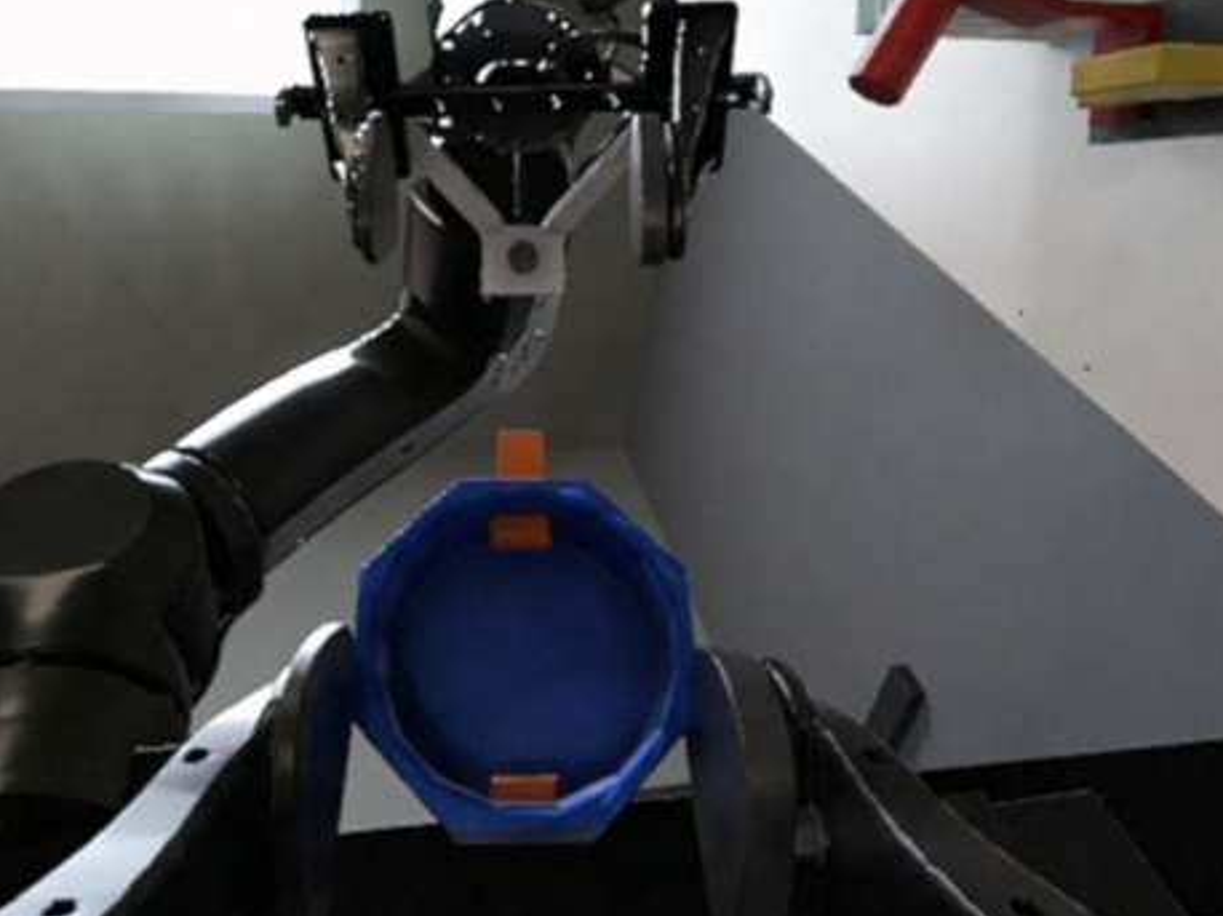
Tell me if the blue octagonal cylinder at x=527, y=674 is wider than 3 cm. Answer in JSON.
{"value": true}
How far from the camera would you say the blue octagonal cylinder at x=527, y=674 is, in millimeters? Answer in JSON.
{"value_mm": 186}
